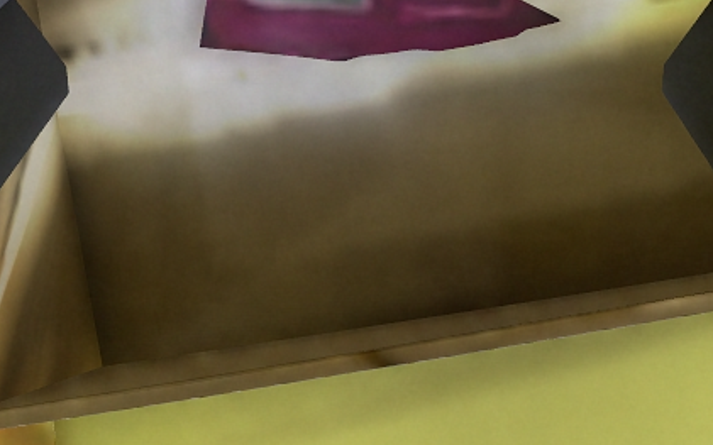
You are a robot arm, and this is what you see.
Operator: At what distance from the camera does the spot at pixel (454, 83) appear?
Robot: About 17 cm.
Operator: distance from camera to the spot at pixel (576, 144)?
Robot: About 17 cm.
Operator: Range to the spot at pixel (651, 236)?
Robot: About 17 cm.
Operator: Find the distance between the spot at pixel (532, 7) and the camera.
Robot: About 17 cm.
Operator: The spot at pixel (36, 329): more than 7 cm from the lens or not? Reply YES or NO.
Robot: YES.
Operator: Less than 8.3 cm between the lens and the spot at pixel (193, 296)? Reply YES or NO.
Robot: NO.
